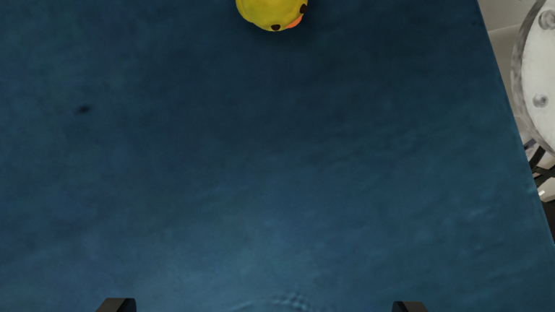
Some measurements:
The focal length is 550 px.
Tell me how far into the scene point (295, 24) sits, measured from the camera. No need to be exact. 0.26 metres
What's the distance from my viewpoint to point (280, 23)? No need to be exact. 0.26 metres
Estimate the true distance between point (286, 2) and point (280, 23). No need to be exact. 0.01 metres
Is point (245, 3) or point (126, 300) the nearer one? point (126, 300)
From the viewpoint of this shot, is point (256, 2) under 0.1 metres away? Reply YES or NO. NO
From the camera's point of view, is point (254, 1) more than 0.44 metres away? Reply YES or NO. NO
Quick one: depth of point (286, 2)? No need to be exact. 0.25 metres
